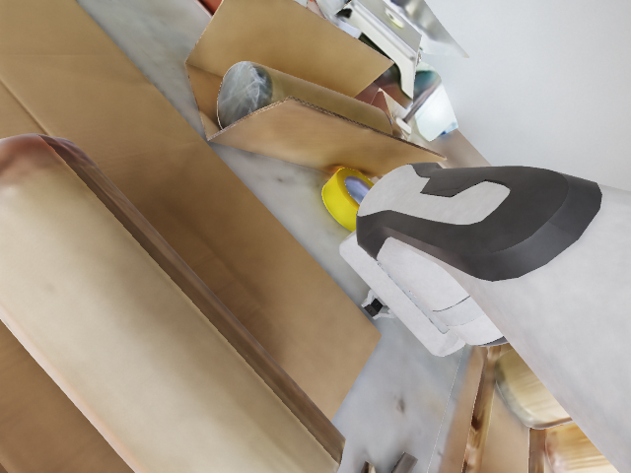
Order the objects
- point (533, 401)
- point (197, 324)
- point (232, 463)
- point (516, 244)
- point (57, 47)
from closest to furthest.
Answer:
1. point (516, 244)
2. point (232, 463)
3. point (197, 324)
4. point (57, 47)
5. point (533, 401)

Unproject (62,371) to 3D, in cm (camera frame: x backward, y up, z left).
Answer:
(-25.3, -8.6, 16.1)

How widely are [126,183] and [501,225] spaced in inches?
16.58

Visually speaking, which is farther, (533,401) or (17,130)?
(533,401)

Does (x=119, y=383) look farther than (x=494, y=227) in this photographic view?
Yes

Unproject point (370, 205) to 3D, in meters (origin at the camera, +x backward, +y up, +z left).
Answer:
(-0.334, 0.026, -0.046)

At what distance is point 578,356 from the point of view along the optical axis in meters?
0.13

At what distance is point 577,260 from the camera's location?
14.3 cm

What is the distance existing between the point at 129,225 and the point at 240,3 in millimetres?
480

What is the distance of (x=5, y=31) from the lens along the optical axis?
491 millimetres

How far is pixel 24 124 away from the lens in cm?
42.6

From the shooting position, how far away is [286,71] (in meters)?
0.78

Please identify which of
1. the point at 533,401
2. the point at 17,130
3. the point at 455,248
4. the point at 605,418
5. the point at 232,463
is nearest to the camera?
the point at 605,418

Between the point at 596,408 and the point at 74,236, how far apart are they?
0.956ft

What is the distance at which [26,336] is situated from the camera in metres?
0.26

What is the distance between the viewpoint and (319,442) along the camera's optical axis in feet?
0.90

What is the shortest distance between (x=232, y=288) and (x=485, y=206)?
332 mm

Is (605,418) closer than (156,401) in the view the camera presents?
Yes

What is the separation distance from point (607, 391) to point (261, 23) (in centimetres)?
69.4

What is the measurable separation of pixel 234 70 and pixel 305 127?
0.529 feet

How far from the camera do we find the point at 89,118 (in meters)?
0.48

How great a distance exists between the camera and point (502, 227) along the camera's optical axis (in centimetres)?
16.7

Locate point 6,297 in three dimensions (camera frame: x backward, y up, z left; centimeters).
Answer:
(-25.5, -3.9, 19.9)
